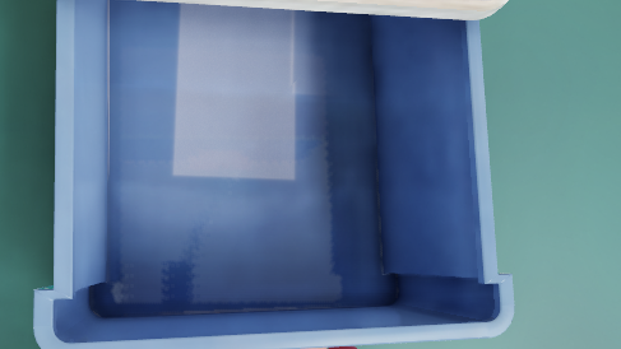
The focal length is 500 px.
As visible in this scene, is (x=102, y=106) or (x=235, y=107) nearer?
(x=102, y=106)

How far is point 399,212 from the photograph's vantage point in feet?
0.631

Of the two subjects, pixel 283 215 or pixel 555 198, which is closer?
pixel 283 215

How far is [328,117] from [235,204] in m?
0.052

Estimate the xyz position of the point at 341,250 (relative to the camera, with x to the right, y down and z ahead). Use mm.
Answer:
(12, 30, 200)

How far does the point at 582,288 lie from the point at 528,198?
0.155 ft

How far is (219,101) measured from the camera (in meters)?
0.197

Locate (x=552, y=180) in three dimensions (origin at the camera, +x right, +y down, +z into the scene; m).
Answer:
(0.109, 0.003, 0.245)

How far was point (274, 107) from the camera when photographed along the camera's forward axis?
0.203m

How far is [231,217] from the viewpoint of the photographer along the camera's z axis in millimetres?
190

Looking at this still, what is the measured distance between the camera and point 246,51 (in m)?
0.204

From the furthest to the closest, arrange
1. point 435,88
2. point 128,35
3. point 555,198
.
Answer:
point 555,198, point 128,35, point 435,88

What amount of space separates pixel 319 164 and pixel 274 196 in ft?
0.074

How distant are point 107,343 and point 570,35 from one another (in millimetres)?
249

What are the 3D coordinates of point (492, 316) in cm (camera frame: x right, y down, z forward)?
(4.9, 3.9, 14.2)

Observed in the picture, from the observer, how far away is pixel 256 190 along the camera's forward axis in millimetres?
195

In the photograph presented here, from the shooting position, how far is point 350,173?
207 millimetres

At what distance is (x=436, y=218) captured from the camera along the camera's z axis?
168 mm

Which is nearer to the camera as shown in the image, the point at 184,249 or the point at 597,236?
the point at 184,249

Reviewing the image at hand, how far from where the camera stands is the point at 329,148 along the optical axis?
0.677 feet

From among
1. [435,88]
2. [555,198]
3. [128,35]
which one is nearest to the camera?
[435,88]

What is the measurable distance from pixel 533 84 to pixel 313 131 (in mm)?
114
